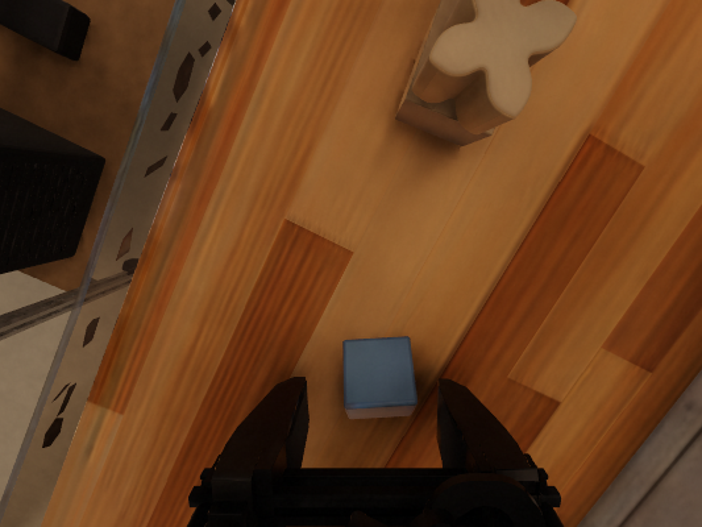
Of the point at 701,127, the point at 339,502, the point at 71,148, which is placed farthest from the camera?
the point at 71,148

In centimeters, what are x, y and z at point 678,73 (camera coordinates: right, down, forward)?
(12.4, -7.2, 12.0)

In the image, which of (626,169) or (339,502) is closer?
(339,502)

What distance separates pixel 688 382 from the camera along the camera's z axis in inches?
5.83

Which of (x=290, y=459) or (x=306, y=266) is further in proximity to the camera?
(x=306, y=266)

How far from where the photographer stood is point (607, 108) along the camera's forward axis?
123mm

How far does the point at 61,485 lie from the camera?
0.167m

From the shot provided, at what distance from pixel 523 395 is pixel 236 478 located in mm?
128

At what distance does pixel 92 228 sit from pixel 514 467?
61.2cm

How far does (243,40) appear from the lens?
0.400 feet

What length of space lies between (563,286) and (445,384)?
0.067m

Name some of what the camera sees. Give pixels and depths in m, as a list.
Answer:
- wooden plus-shaped block (473, 53): 0.070 m

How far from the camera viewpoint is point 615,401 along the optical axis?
0.496 feet

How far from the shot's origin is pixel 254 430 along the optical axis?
10.2 cm

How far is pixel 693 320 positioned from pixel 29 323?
638 millimetres

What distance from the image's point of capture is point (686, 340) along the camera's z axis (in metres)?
0.144

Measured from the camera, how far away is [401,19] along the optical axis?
0.119 m

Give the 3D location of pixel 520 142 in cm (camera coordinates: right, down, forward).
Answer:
(6.7, -4.7, 12.7)
